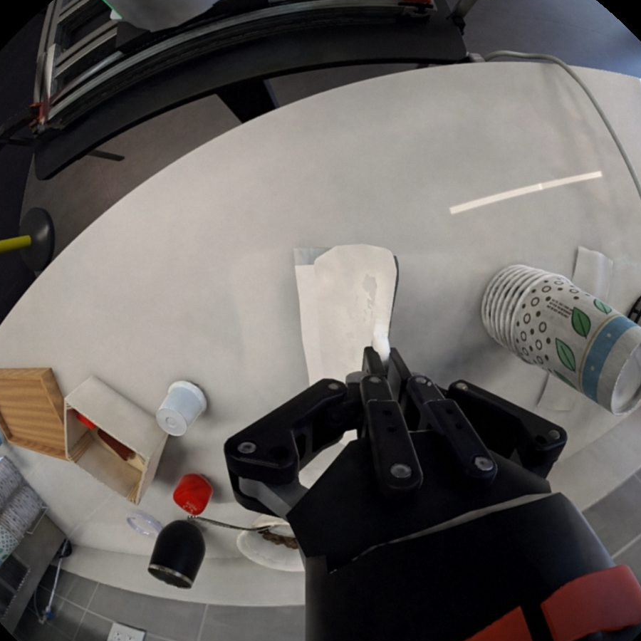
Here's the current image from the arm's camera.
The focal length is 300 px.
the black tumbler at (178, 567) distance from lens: 30.5 centimeters
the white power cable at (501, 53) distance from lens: 19.4 centimeters
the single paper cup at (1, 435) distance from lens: 37.6 centimeters
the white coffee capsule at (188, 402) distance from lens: 28.5 centimeters
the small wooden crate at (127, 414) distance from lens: 30.2 centimeters
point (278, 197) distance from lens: 25.1 centimeters
